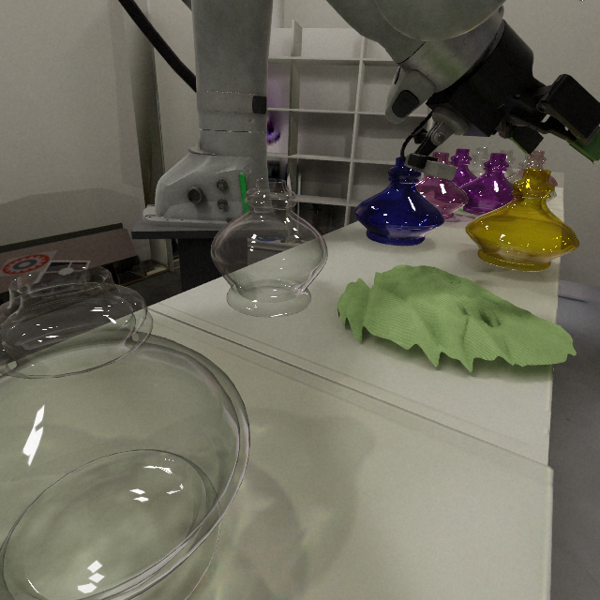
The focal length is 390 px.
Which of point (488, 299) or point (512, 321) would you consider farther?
point (488, 299)

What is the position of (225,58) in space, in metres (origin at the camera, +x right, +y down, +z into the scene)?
(-0.103, -0.333, 0.537)

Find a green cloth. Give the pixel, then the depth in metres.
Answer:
(414, 318), 0.333 metres

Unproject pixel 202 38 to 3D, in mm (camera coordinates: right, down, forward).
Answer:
(-133, -354, 529)

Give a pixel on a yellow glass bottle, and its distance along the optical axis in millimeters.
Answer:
(526,222), 521 millimeters

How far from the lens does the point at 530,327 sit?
1.084 feet

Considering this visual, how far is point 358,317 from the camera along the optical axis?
1.180ft

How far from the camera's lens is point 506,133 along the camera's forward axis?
461mm

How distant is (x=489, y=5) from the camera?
0.769 ft

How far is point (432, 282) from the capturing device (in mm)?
383

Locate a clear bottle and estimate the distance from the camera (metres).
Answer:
(277, 273), 0.348 metres

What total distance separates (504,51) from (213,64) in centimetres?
37.7

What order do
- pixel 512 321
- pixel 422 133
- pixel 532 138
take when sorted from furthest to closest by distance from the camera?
pixel 532 138 > pixel 422 133 > pixel 512 321

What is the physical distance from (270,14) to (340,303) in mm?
420

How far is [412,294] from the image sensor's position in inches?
14.28

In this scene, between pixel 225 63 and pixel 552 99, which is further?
pixel 225 63

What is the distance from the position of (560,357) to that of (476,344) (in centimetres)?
6.6

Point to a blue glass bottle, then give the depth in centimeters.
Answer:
(393, 224), 59.2 centimeters

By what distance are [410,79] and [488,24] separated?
7.4cm

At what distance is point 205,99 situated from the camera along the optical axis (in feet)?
1.901

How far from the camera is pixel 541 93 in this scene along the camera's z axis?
361 millimetres
